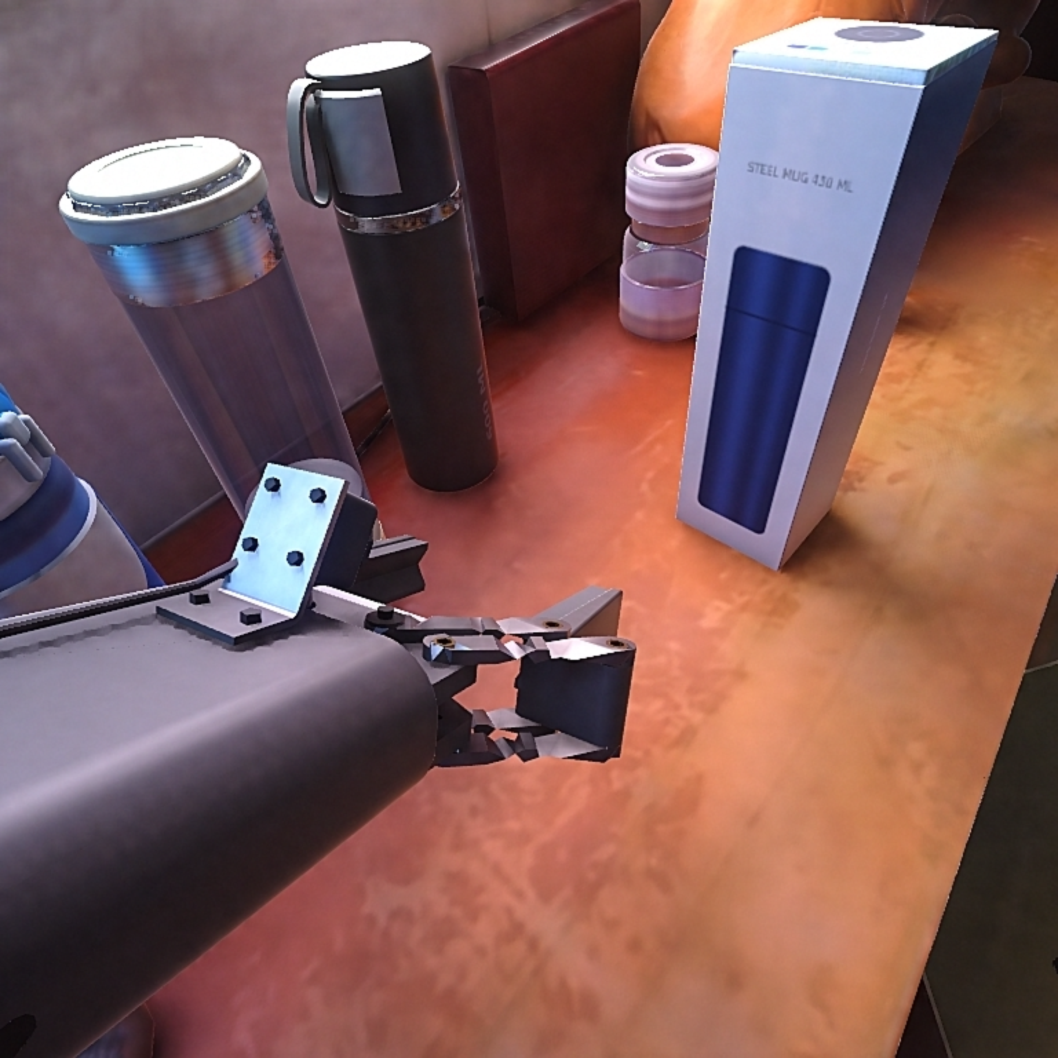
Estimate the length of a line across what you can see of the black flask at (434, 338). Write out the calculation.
True span ~ 6.3 cm
Edges: (373, 349), (482, 331)
Apparent span = sqrt((482 - 373)**2 + (349 - 331)**2) = 110 px
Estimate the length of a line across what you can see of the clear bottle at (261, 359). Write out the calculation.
True span ~ 6.5 cm
Edges: (169, 391), (316, 341)
Apparent span = sqrt((316 - 169)**2 + (391 - 341)**2) = 155 px
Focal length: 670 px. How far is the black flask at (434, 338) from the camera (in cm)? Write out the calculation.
Distance from the camera = focal length * true span / apparent span = 670 * 6.3 / 110 = 38.4 cm
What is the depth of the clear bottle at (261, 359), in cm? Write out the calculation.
Distance from the camera = focal length * true span / apparent span = 670 * 6.5 / 155 = 28.1 cm
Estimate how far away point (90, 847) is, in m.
0.091
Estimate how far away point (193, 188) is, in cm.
22.9
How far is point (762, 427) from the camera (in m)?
0.327
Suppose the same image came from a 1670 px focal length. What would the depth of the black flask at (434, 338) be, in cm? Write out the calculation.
Distance from the camera = focal length * true span / apparent span = 1670 * 6.3 / 110 = 95.6 cm
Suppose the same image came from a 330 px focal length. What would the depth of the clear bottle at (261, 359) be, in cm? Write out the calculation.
Distance from the camera = focal length * true span / apparent span = 330 * 6.5 / 155 = 13.8 cm
